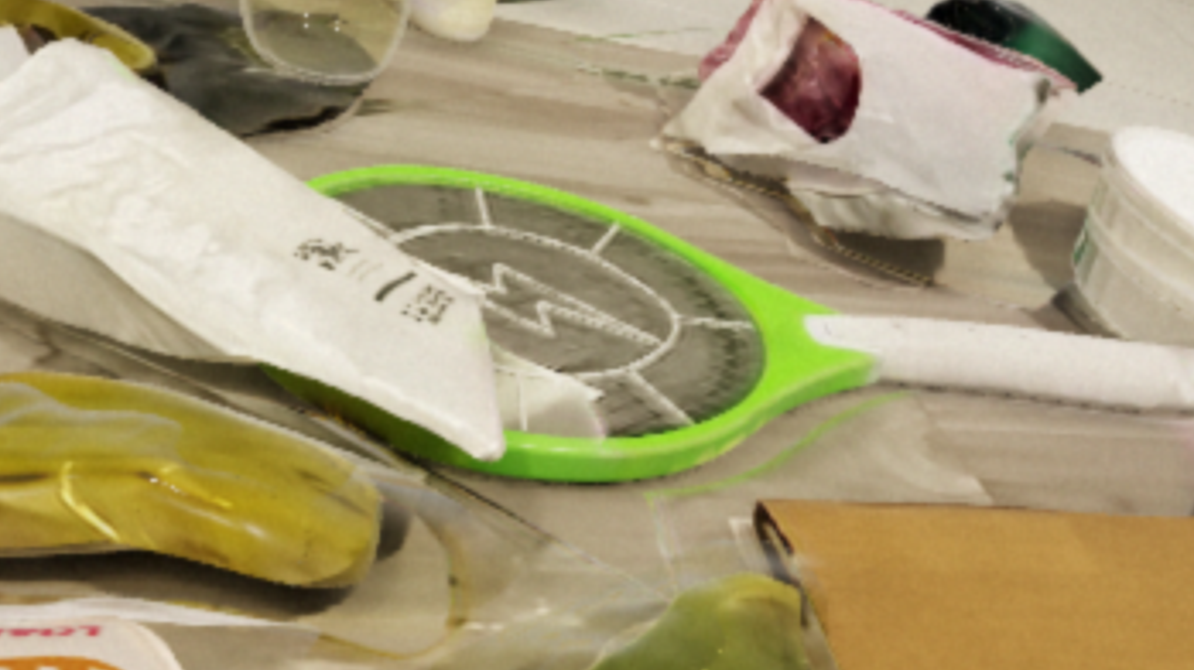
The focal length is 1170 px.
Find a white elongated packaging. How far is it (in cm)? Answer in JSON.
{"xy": [46, 145], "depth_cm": 39.7}
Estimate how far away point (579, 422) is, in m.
0.456
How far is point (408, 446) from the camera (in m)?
0.428
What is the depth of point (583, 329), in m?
0.504
